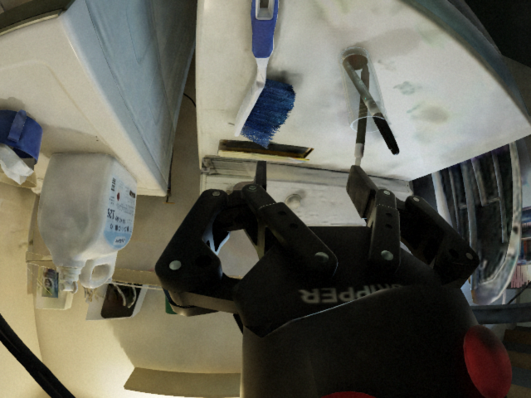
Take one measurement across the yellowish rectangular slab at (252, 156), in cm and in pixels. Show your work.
Physical size ~ 21.3 cm
Edges: (218, 153), (306, 161)
Size in pixels = sqrt((306 - 218)**2 + (161 - 153)**2) = 88 px
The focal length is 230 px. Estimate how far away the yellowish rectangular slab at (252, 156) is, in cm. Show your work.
Depth = focal length * physical size / size in pixels = 230 * 21.3 / 88 = 55.7 cm
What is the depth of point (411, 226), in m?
0.118
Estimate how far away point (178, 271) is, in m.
0.072
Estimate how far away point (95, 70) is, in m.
0.159
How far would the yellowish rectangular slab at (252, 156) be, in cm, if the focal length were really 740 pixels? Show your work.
Depth = focal length * physical size / size in pixels = 740 * 21.3 / 88 = 179.1 cm
